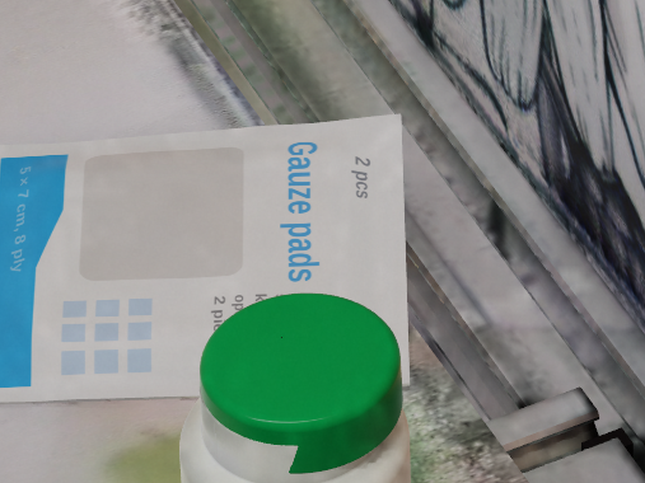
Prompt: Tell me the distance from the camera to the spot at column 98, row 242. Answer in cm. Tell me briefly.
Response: Its depth is about 104.7 centimetres.

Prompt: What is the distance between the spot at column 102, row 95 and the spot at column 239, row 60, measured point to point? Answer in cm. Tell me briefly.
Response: Around 10.6 centimetres, point to point.

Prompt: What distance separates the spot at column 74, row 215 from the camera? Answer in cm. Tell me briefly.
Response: It's about 105.4 centimetres away.

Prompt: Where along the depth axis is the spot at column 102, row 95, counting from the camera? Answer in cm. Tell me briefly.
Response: Roughly 109.6 centimetres.

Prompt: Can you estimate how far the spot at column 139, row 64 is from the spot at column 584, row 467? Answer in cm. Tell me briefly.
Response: Around 17.2 centimetres.

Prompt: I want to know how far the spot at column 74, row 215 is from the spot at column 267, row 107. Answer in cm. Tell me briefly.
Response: approx 12.6 centimetres

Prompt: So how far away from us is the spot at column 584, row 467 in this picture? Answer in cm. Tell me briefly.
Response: 102.0 centimetres.

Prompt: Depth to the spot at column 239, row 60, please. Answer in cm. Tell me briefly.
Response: The spot at column 239, row 60 sits about 119.6 centimetres away.

